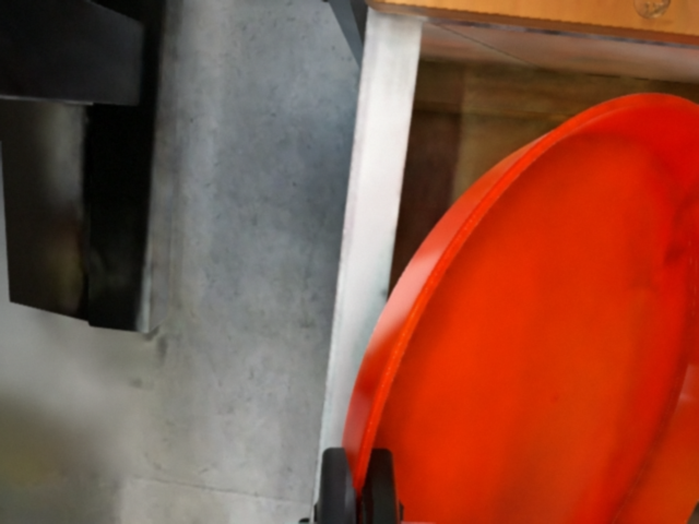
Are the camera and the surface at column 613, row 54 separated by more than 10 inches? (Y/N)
N
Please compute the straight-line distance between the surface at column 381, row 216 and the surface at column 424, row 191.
around 3.1 inches
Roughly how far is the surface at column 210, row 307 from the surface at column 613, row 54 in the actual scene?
around 25.2 inches
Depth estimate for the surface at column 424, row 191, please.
around 9.3 inches
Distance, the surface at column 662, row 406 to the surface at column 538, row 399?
around 3.3 inches
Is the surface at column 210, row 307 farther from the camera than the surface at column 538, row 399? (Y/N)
Y
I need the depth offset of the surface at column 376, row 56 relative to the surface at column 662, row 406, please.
around -3.9 inches
